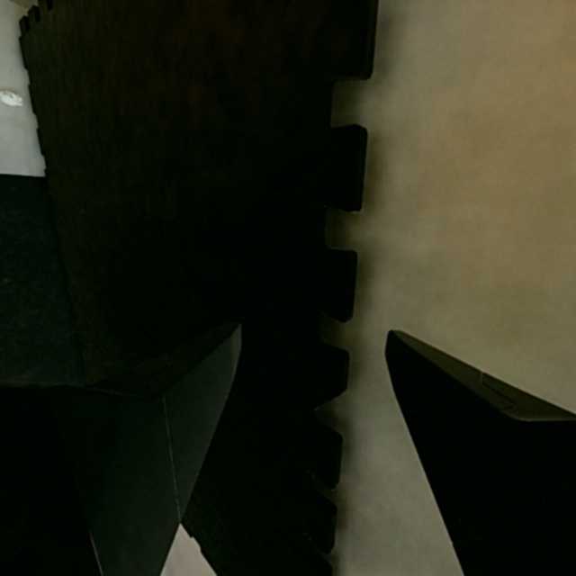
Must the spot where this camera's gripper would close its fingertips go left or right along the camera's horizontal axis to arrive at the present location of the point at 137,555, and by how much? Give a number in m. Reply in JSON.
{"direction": "left", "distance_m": 0.036}

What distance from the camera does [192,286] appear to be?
25.2 cm

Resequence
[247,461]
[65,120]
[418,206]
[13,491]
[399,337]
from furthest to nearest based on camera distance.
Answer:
[65,120]
[247,461]
[418,206]
[399,337]
[13,491]

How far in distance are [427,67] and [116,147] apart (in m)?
0.292

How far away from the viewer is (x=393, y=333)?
99 mm

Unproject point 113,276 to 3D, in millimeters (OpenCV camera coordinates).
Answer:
(-226, -15, 378)

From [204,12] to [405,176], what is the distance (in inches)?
6.36

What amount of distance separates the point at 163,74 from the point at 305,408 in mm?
263

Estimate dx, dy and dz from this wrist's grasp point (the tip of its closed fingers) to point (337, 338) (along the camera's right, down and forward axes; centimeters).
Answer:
(2.3, 1.5, 8.5)

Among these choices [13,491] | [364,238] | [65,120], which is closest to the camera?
[13,491]

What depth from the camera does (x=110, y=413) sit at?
42 millimetres

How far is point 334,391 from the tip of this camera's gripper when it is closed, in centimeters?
7.6

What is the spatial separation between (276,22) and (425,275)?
14.9cm

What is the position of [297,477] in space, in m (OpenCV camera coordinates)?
(0.007, 0.134, 0.207)

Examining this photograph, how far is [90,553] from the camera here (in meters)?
0.042

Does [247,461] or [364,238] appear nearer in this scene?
[364,238]

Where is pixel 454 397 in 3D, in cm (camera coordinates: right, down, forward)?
(3.7, 2.5, 6.5)

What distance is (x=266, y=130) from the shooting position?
165 mm

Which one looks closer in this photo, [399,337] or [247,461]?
[399,337]

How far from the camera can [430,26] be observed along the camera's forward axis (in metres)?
0.132

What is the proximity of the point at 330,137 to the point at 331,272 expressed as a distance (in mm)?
66

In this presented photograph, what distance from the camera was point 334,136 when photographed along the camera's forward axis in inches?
5.47

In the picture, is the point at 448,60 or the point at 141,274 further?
the point at 141,274

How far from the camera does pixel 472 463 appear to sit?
0.060 meters

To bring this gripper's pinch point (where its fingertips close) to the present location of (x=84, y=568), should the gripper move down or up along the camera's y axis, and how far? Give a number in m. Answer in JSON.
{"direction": "down", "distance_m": 0.023}

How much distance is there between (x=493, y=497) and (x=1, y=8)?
758mm

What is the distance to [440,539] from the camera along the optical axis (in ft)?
0.524
